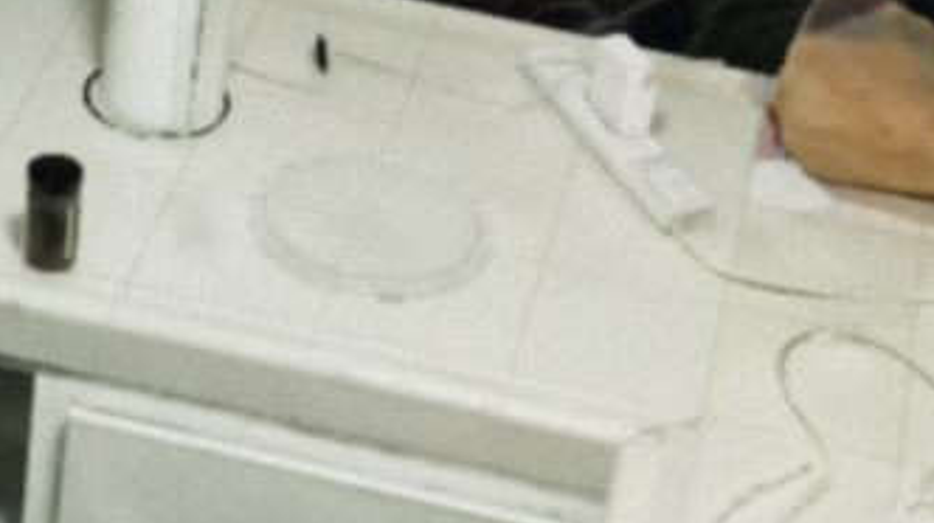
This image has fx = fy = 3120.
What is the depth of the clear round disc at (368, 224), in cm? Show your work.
Physical size ≈ 20.1 cm
Edges: (250, 224), (491, 224)
Size in the image = 491 - 250 = 241 px
Distance from the camera = focal length · physical size / size in the image = 3120 · 20.1 / 241 = 260.2 cm
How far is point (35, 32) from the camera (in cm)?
275.1
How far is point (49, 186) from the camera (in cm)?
240.6
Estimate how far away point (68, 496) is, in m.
2.502
